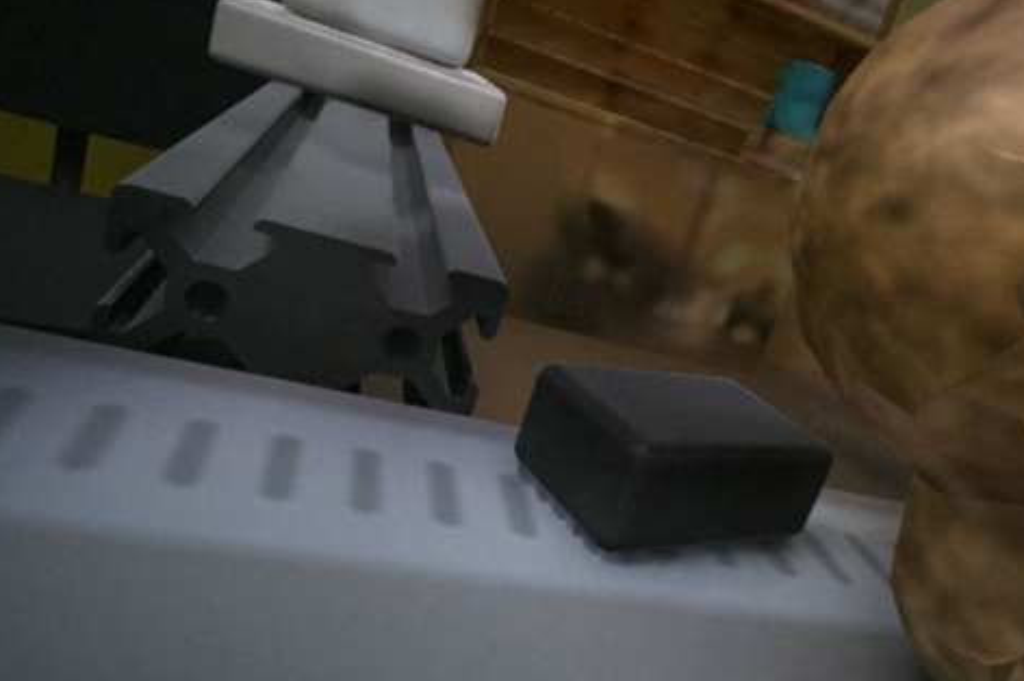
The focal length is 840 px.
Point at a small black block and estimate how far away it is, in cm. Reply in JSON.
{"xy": [684, 458], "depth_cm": 11.8}
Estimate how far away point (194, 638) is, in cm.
8.0
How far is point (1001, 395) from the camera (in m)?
0.076
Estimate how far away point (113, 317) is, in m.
0.132
